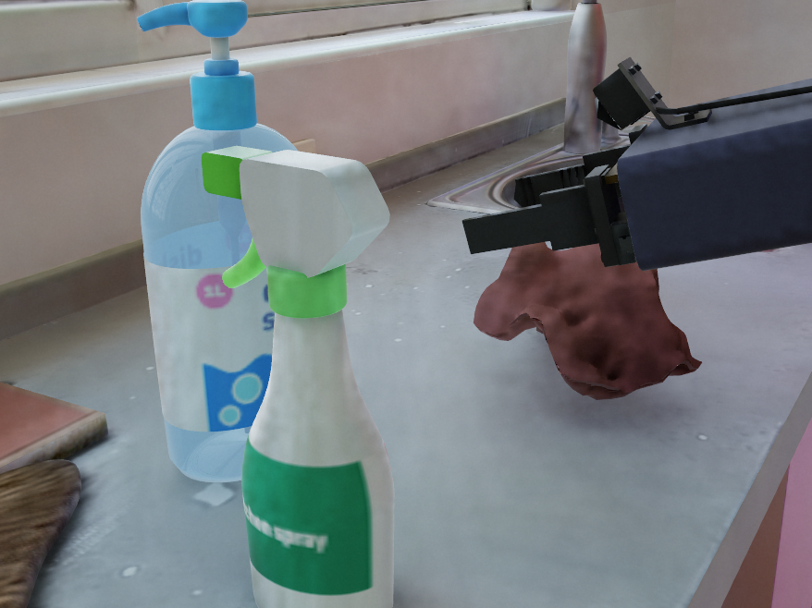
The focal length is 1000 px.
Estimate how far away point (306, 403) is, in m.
0.43
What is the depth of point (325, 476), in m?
0.43
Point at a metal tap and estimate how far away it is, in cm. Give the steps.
Location: (578, 109)
Edges: (582, 153), (588, 2)
Apparent span = √((588 − 582)² + (153 − 2)²) = 151 px
Real span ≈ 21.8 cm
Distance = focal length × real span / apparent span = 1000 × 21.8 / 151 = 144.4 cm
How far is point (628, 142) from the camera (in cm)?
159.8
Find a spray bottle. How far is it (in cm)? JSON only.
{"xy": [336, 512], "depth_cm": 43.0}
